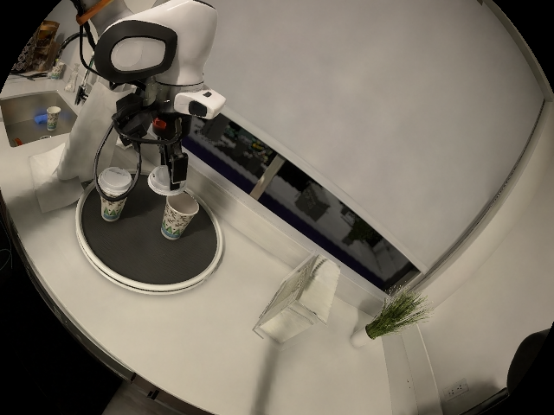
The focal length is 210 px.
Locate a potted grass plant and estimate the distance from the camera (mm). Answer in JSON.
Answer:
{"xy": [399, 313], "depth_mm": 550}

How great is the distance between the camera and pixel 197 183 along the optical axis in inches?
28.33

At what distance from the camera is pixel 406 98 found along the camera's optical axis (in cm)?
54.9

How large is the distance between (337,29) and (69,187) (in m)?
0.965

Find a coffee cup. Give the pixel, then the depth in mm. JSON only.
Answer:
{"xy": [186, 204], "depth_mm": 527}

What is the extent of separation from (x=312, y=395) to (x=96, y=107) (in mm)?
927

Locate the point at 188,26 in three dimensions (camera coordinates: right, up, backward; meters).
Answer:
(-0.113, 0.232, -0.174)

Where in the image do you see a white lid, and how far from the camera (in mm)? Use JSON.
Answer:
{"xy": [155, 182], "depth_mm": 373}

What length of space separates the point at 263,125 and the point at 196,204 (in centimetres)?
36.4

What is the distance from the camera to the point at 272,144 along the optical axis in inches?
27.53

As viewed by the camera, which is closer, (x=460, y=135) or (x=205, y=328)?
(x=205, y=328)

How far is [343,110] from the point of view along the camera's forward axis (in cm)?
61.5

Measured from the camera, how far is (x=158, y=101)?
247 millimetres

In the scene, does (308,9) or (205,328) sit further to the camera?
(308,9)

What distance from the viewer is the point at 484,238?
604 mm

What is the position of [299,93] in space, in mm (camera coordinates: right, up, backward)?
(77, 383, -619)

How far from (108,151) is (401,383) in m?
1.370

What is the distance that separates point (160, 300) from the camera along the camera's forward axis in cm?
38.0

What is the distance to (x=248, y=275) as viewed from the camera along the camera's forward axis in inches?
24.39

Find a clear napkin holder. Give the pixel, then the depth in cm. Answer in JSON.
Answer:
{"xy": [276, 321], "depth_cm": 42.8}

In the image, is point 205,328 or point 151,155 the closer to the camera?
point 205,328
